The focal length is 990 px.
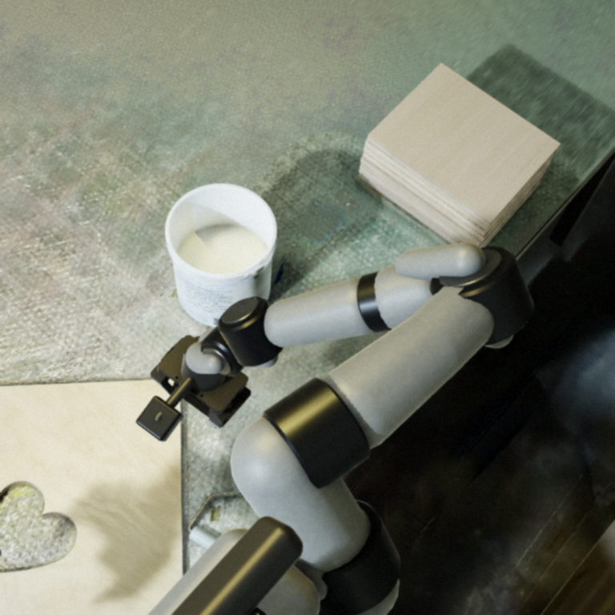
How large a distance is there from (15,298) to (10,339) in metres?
0.072

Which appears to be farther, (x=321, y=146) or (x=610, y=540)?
(x=610, y=540)

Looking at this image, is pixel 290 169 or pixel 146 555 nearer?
pixel 146 555

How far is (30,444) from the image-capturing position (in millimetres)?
1452

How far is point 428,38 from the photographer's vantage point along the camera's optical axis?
72.99 inches

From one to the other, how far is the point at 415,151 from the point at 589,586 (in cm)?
100.5

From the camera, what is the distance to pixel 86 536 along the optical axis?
4.593 feet

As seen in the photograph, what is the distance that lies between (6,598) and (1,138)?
0.778 meters

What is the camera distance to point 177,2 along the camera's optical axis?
1855 mm

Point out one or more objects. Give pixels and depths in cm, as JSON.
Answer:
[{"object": "white bucket", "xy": [235, 269], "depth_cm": 153.3}, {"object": "paint roller", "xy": [196, 536], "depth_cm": 140.4}, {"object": "plywood blank", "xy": [444, 155], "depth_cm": 157.8}]

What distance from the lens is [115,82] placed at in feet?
5.790

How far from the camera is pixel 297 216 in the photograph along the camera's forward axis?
1.666 m

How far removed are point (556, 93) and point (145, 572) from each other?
1.115 metres

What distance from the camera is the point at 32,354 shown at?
1529mm

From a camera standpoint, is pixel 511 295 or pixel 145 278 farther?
pixel 145 278

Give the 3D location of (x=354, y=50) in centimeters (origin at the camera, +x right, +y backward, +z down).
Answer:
(8.7, -183.0, -47.4)

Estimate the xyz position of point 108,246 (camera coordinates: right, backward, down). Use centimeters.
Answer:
(-32.5, -162.0, -10.0)

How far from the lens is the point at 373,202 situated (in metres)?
1.688
